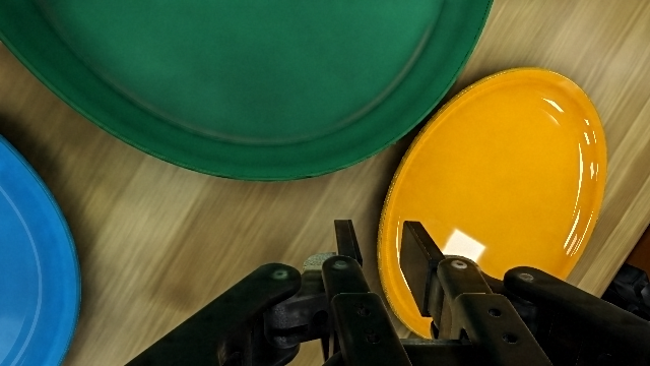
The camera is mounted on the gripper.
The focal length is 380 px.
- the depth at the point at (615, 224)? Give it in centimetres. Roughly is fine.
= 30
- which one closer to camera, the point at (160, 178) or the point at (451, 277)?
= point at (451, 277)
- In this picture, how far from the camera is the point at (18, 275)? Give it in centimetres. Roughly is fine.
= 15
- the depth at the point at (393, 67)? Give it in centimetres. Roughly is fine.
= 17
